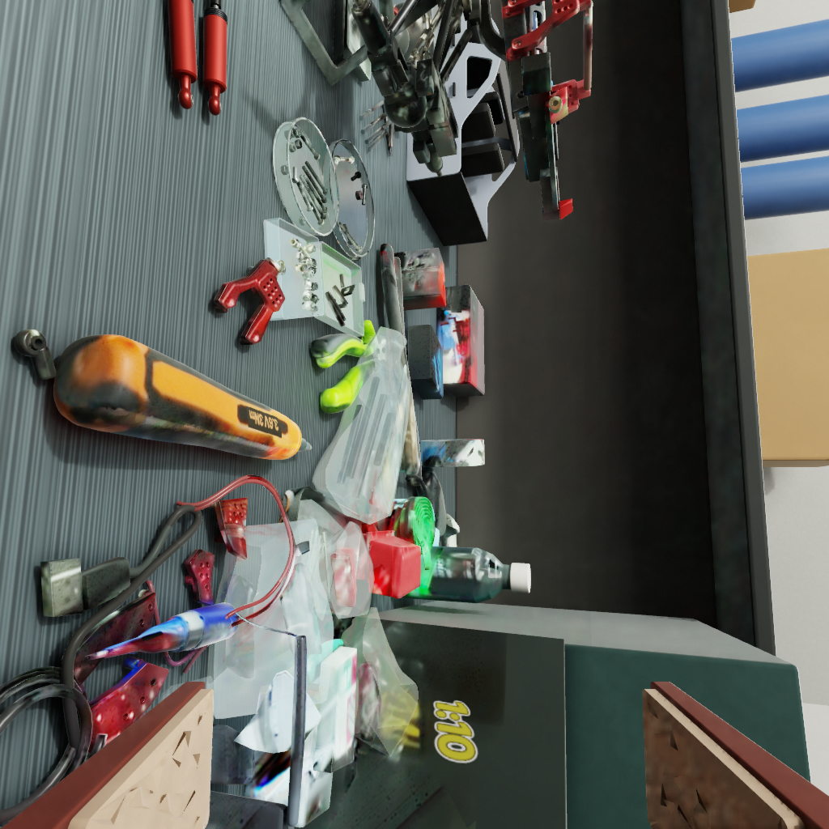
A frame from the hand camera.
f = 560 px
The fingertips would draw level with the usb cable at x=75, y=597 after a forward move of 0.099 m.
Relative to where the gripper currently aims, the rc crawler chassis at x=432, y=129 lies 0.010 m to the right and 0.286 m up.
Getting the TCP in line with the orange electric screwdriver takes 0.098 m to the left and 0.079 m up.
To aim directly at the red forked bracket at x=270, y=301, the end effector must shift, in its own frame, up.
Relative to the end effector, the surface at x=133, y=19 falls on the left.
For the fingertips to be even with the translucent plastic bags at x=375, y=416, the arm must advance 0.314 m.
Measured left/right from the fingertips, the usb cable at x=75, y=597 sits 0.122 m to the left.
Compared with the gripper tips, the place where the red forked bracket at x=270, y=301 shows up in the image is higher.
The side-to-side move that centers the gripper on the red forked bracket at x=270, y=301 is 0.084 m to the left.
